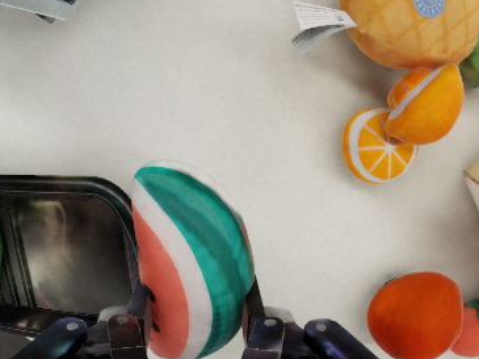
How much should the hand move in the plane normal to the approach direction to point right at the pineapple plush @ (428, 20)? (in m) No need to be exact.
The alignment correction needed for the pineapple plush @ (428, 20) in the gripper's own frame is 0.13 m right and 0.14 m up.
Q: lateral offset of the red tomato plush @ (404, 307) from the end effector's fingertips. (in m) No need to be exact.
The lateral offset of the red tomato plush @ (404, 307) from the gripper fingertips is 0.15 m right.
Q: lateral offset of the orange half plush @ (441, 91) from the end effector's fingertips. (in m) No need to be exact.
The lateral offset of the orange half plush @ (441, 91) from the gripper fingertips is 0.13 m right.
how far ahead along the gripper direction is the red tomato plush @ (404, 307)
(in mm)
In the pointing direction, the distance still to close between the jaws and the red tomato plush @ (404, 307) is 53 mm.
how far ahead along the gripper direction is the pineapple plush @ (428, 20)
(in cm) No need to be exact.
Ignoring sideways offset, the pineapple plush @ (428, 20) is ahead of the fingertips along the gripper's pointing direction by 3 cm.
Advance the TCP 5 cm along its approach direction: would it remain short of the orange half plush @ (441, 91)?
No
